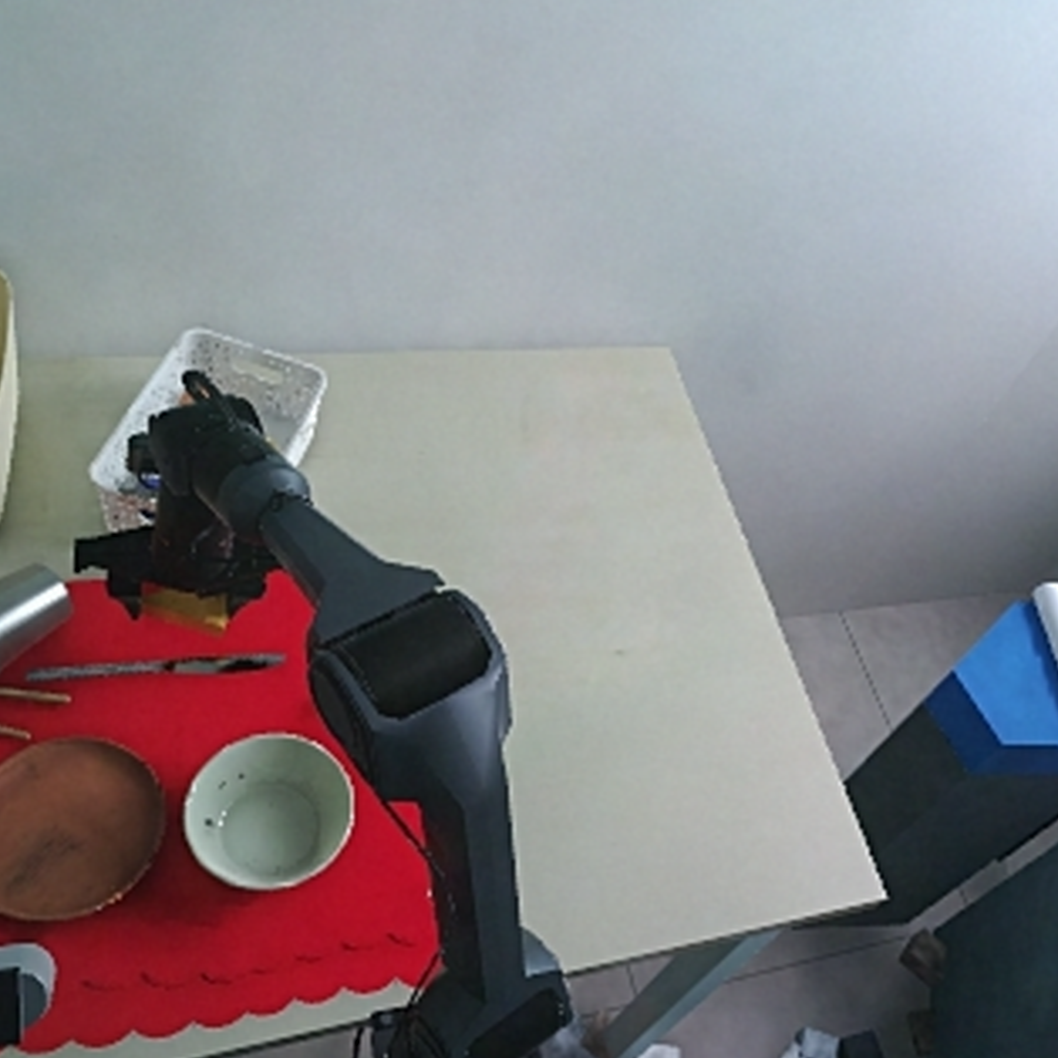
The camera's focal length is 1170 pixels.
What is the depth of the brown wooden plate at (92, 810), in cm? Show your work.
Real span ≈ 14.7 cm
Edges: (58, 738), (58, 922)
Span in the image = 922 − 738 = 184 px
Depth = focal length × real span ÷ span in the image = 1170 × 14.7 ÷ 184 = 93.5 cm
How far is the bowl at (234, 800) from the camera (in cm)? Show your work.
Real span ≈ 13.0 cm
Edges: (182, 812), (352, 812)
Span in the image = 352 − 182 = 170 px
Depth = focal length × real span ÷ span in the image = 1170 × 13.0 ÷ 170 = 89.5 cm
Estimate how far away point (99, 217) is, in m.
1.089
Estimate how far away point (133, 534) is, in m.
0.906
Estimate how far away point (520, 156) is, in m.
1.169
